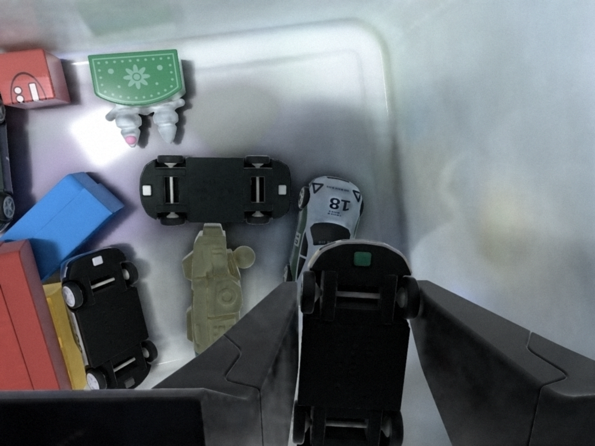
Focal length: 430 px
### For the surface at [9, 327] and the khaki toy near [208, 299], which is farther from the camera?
The khaki toy near [208, 299].

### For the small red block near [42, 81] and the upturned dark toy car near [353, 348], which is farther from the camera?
The small red block.

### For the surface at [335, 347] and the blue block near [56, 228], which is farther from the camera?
The blue block near [56, 228].

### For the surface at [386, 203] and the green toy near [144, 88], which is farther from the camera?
The surface at [386, 203].

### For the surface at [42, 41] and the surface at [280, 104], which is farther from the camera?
The surface at [280, 104].

